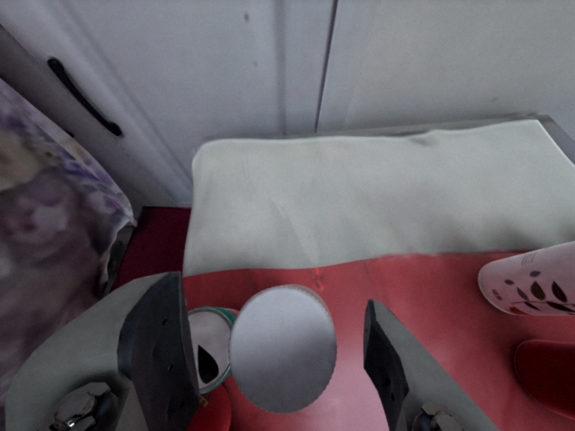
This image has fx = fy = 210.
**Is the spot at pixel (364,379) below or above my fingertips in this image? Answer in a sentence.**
In the image, the spot at pixel (364,379) is below the fingertips.

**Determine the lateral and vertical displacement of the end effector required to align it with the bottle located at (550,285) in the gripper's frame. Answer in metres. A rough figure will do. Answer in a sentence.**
Move the gripper 0.25 m to the right and 0.06 m down.

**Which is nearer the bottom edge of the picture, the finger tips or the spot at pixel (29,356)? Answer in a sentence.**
The spot at pixel (29,356) is nearer the bottom of the picture than the finger tips.

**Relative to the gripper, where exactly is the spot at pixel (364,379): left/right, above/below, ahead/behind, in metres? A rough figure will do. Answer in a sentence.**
Relative to the jaws and in their own frame, the spot at pixel (364,379) is 0.09 m to the right, 0.18 m down and 0.09 m forward.

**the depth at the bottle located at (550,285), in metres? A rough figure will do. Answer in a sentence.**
The distance from the camera to the bottle located at (550,285) is 0.20 m.

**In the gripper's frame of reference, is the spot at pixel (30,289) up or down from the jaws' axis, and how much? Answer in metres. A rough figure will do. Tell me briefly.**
You'd move 0.13 m down.

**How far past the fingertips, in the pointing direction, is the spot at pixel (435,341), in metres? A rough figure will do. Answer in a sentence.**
Ignoring sideways offset, the spot at pixel (435,341) is ahead of the fingertips along the tool axis by 0.11 m.

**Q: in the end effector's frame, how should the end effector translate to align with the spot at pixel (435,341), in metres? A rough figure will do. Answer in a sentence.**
Centering the claw on the spot at pixel (435,341) means moving it 0.18 m to the right and 0.16 m down.

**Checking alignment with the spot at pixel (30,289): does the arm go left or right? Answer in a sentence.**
Aligning the TCP with the spot at pixel (30,289) requires a shift to the left.

